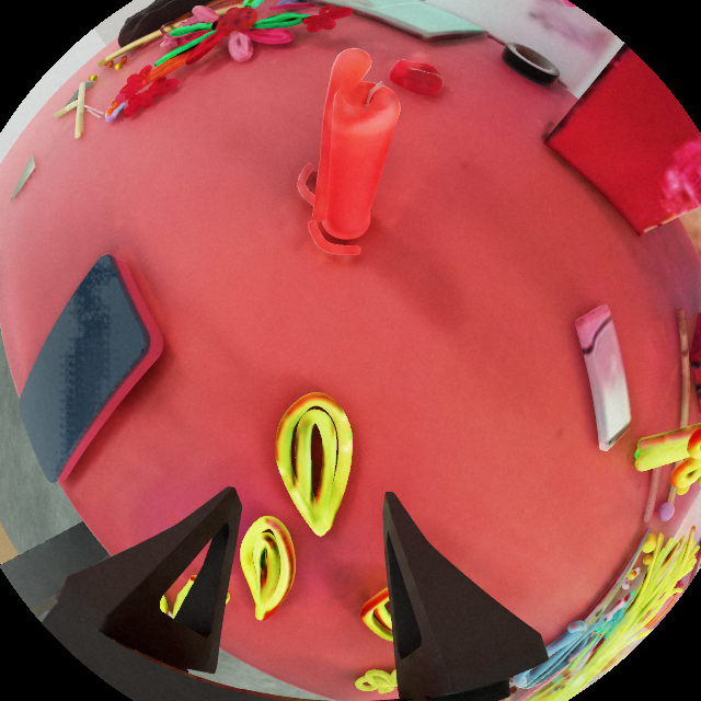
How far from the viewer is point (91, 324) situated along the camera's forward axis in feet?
0.361

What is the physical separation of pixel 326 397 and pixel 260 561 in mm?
97

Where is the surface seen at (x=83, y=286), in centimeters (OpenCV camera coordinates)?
(-15.7, -3.8, 11.1)

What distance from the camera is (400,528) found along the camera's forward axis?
0.229 feet

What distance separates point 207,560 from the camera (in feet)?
0.248

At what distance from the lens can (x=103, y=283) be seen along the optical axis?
0.111m

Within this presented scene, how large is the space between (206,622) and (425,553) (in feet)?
0.269

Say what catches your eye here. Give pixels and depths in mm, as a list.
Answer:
- red-orange cylinder (356, 148): 72 mm
- pale green board (431, 38): 138 mm
- dark rectangular block (61, 375): 108 mm
- white pink rectangular block (605, 347): 116 mm

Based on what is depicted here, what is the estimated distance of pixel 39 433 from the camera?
0.347 feet

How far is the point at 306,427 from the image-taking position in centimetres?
11.7

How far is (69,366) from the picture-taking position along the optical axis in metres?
0.109

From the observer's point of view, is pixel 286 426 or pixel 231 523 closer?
pixel 231 523

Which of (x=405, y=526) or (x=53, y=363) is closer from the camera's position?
(x=405, y=526)

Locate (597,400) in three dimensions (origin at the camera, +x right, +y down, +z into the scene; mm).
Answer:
(141, 29, 118)

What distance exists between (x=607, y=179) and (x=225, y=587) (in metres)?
0.319

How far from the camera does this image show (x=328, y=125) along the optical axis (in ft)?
0.239

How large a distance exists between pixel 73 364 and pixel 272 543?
0.492 feet
